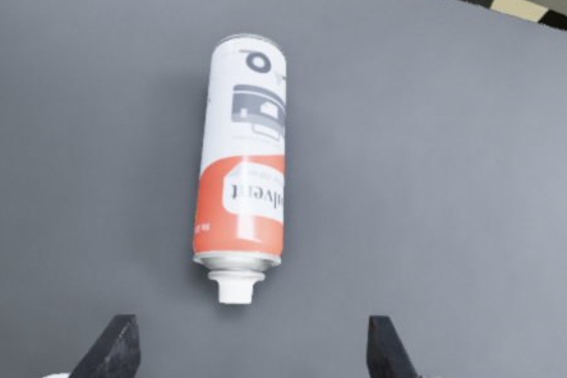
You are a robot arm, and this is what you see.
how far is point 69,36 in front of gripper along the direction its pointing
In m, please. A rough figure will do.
0.18 m
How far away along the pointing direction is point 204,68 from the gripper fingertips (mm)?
168 mm
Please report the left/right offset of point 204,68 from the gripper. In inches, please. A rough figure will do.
2 in to the left
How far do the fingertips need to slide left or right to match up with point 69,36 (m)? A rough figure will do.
0.16 m to the left
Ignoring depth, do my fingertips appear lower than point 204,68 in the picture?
yes
